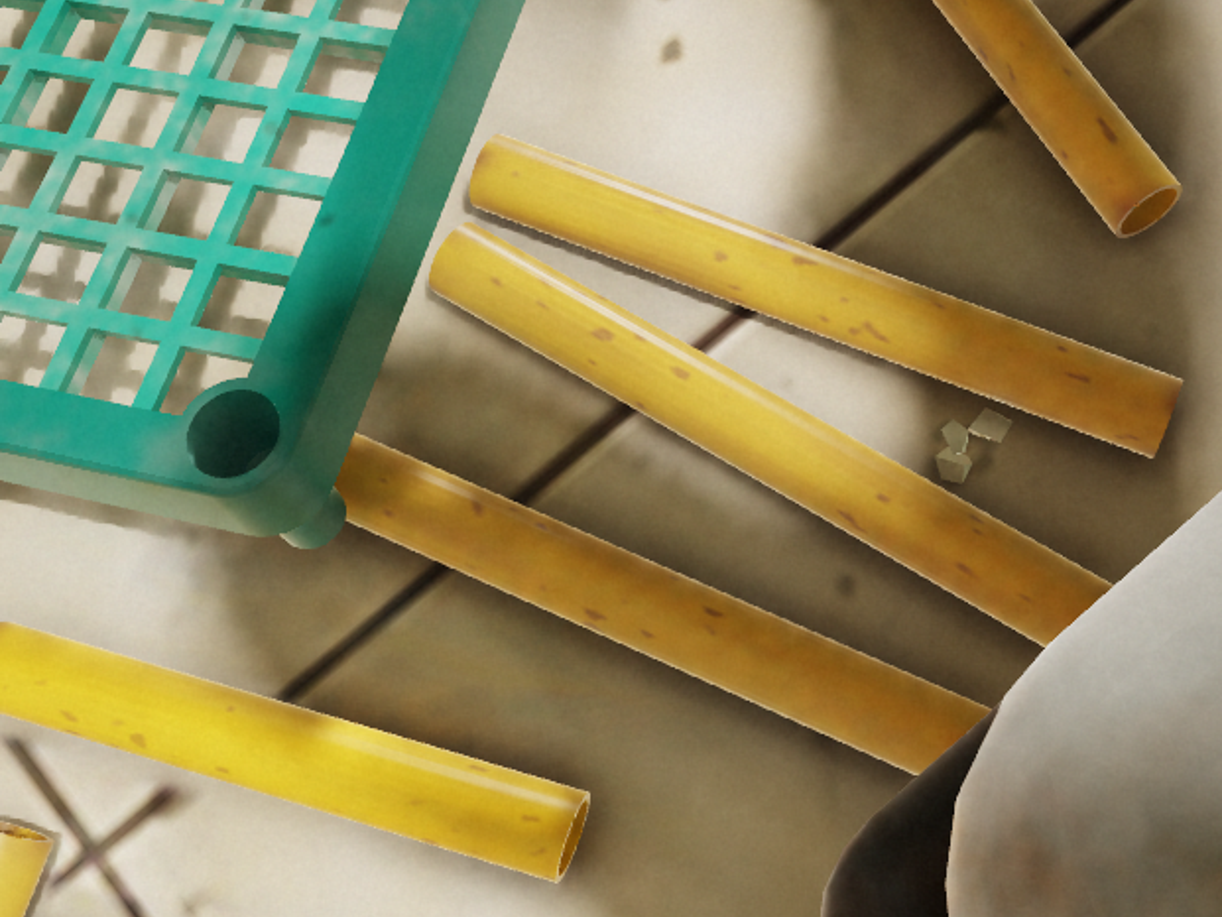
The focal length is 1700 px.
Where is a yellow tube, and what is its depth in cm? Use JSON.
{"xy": [825, 697], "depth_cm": 36.3}
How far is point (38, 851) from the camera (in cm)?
33.9
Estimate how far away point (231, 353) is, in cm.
34.9
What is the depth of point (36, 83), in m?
0.396
